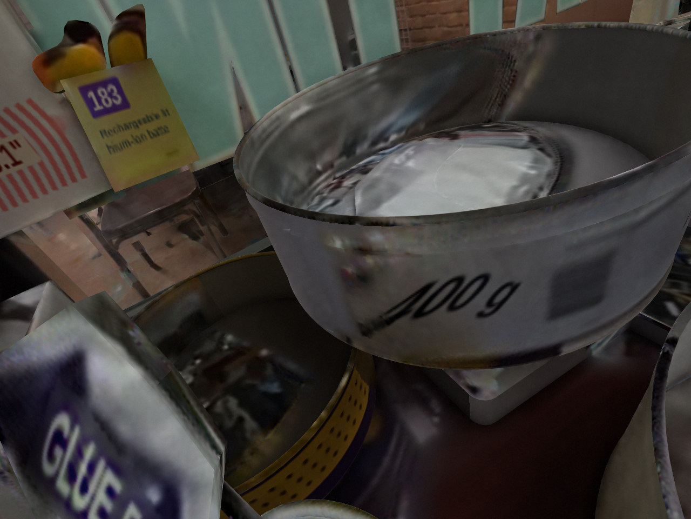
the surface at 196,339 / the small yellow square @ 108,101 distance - 16 centimeters
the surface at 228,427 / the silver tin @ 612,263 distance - 20 centimeters
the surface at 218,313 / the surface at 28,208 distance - 13 centimeters
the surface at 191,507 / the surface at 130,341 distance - 4 centimeters
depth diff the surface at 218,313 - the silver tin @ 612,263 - 17 centimeters
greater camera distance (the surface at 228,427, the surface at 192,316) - The surface at 192,316
